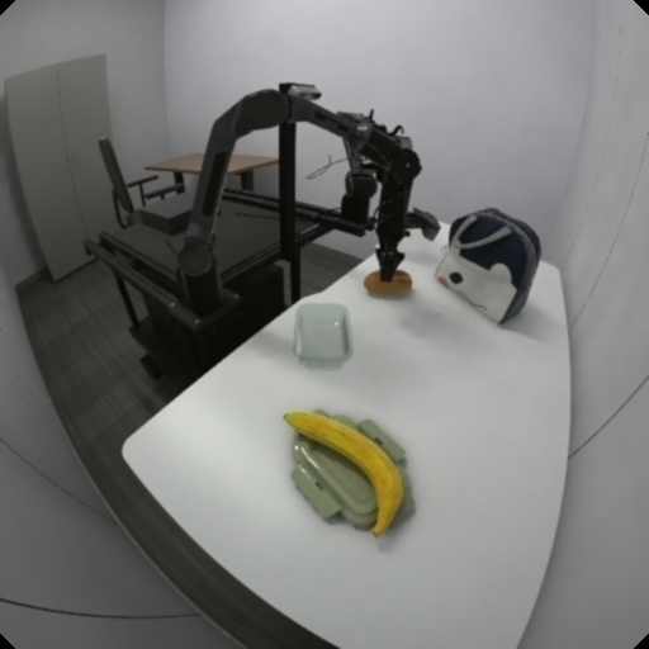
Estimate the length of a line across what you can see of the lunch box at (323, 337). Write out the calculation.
True size ≈ 9.8 cm
Edge pixels: (294, 337), (352, 337)
Size in the image = 352 - 294 = 58 px
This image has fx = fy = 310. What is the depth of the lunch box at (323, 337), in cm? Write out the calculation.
Distance = focal length × true size / size in the image = 310 × 9.8 / 58 = 52.4 cm
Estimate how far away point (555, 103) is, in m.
0.965
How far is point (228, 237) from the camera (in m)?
0.952
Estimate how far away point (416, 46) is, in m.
1.188
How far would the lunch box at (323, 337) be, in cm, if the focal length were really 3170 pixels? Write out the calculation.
Distance = focal length × true size / size in the image = 3170 × 9.8 / 58 = 535.6 cm
